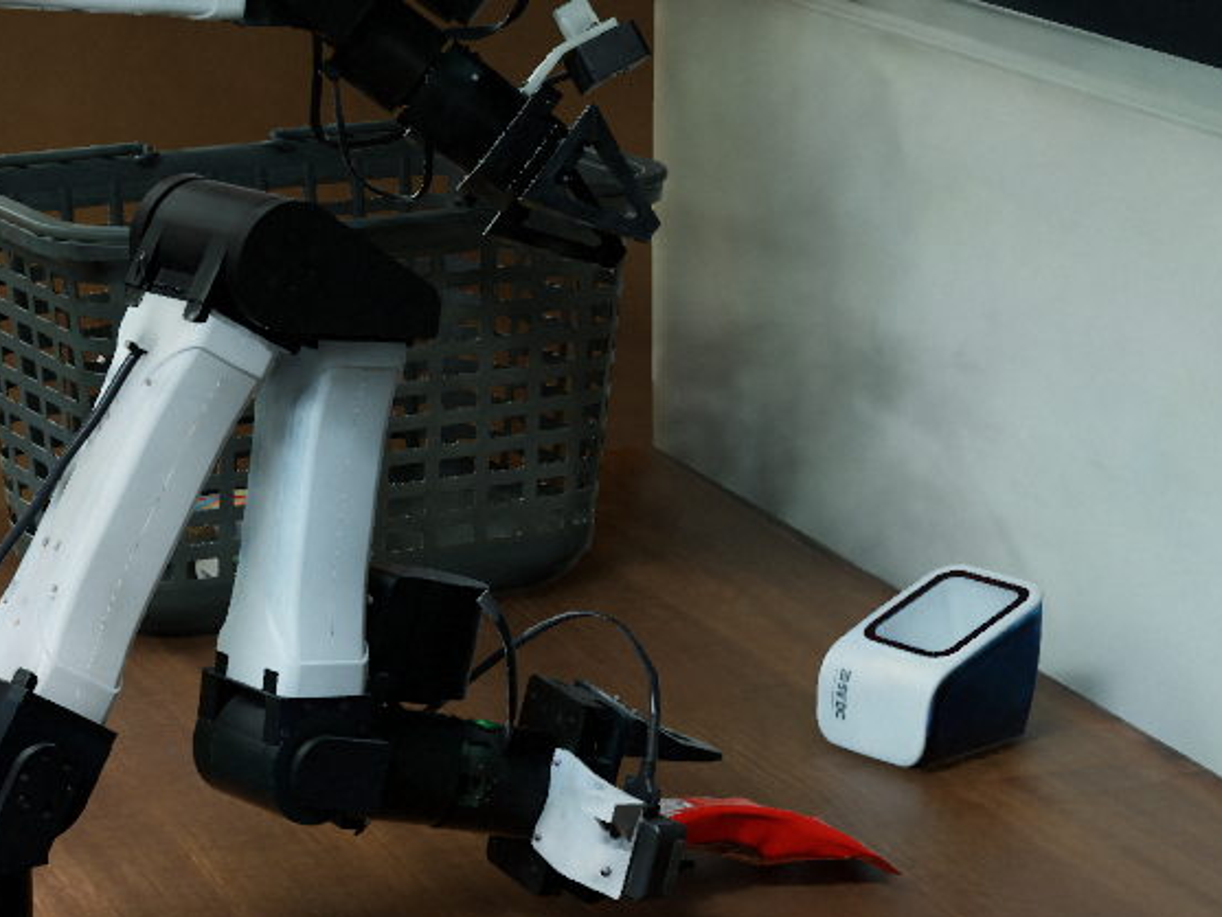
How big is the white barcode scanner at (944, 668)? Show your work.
True size ≈ 11.8 cm
Edges: (836, 641), (1035, 691)
Size in pixels = √((1035 - 836)² + (691 - 641)²) = 205 px
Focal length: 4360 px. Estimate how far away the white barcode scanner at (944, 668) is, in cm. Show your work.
Distance = focal length · true size / size in pixels = 4360 · 11.8 / 205 = 251.0 cm
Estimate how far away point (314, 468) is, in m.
2.08
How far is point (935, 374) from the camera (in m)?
2.78
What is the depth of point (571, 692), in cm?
221.0
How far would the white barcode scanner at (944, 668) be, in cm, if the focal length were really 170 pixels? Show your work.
Distance = focal length · true size / size in pixels = 170 · 11.8 / 205 = 9.8 cm
